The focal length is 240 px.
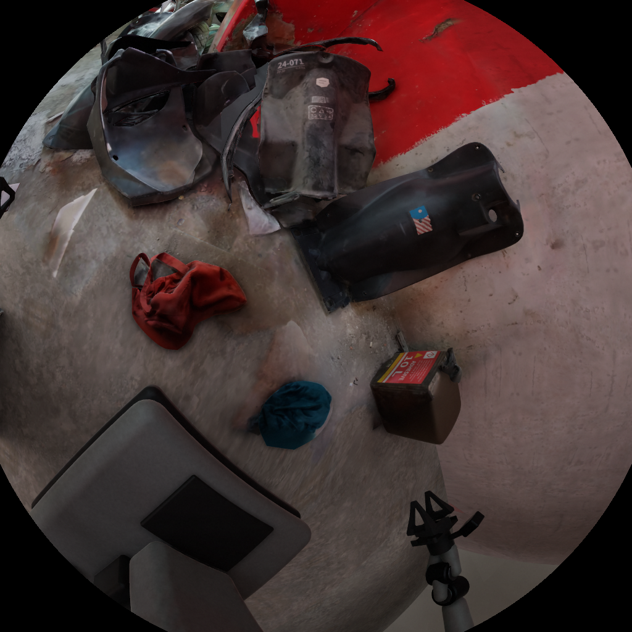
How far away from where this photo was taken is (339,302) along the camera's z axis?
28.74 inches

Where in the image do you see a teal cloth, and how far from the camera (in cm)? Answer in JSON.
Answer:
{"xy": [302, 400], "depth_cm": 60.4}

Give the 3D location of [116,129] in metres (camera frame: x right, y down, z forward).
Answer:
(-0.516, -0.482, 0.331)

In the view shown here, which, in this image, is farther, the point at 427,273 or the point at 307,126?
the point at 427,273

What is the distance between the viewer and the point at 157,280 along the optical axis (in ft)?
1.434

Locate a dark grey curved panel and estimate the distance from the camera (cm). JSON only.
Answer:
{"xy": [386, 226], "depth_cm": 58.0}

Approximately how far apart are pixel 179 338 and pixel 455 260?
75.0 centimetres

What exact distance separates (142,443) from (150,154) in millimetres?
658

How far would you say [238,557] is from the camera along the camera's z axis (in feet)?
0.882

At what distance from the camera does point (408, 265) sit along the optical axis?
63.9 centimetres

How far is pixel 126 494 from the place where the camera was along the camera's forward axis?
0.694ft

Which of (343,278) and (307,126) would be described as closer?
(307,126)

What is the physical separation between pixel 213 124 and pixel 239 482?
2.995ft

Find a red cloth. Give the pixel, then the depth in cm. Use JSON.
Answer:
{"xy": [156, 311], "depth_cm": 37.2}

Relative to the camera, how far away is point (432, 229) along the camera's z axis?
0.533 metres

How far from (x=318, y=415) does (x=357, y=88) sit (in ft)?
3.043

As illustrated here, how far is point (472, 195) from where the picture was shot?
1.390 feet

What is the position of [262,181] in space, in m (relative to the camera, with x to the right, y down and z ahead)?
(-0.151, -0.381, 0.595)

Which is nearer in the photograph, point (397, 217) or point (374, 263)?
point (397, 217)

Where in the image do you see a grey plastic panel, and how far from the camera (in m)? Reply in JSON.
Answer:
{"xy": [309, 110], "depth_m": 0.438}

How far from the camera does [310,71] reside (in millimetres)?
376
